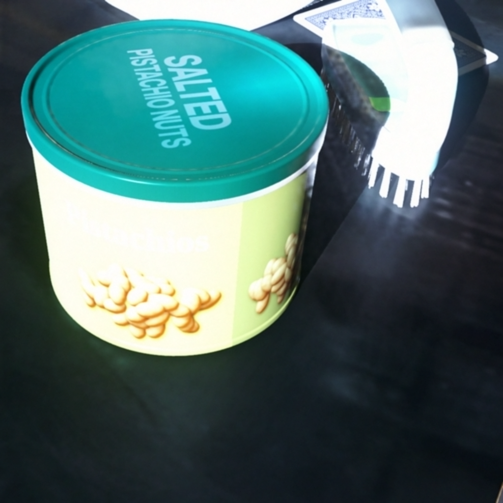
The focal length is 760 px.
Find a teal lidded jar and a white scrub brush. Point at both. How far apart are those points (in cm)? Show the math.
Teal lidded jar: at (157, 281), depth ≈ 21.0 cm
White scrub brush: at (371, 66), depth ≈ 31.3 cm
Gap in the image plane ≈ 11.3 cm
Depth gap = 31.3 − 21.0 = 10.3 cm
Total distance = √(gap in the image plane² + depth gap²) = √(11.3² + 10.3²) = 15.3 cm
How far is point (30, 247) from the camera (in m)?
0.262
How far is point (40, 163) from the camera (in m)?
0.207
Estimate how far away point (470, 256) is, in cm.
27.5
